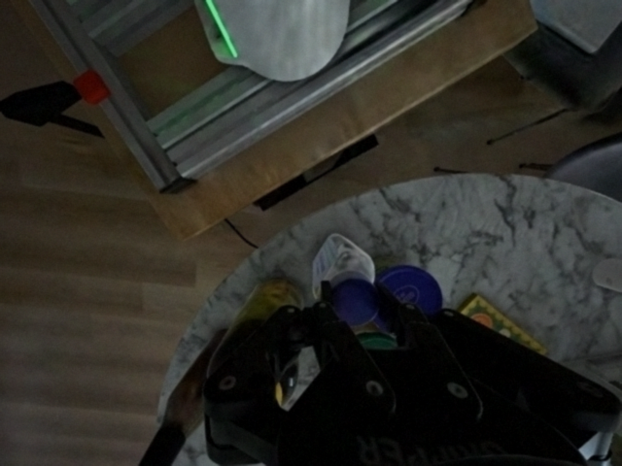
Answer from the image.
Estimate how far from the lens the bottle at (342, 252) is.
about 6.9 inches
Determine the distance from point (553, 300) to the bottle at (342, 252).
about 15.0 inches
Can you tell if point (286, 37) is more than 4.2 inches away from the camera?
yes
Which is nearer to the camera, would you say: point (319, 362) or point (181, 135)?
point (319, 362)
Say the depth of point (569, 403).
about 2.4 inches
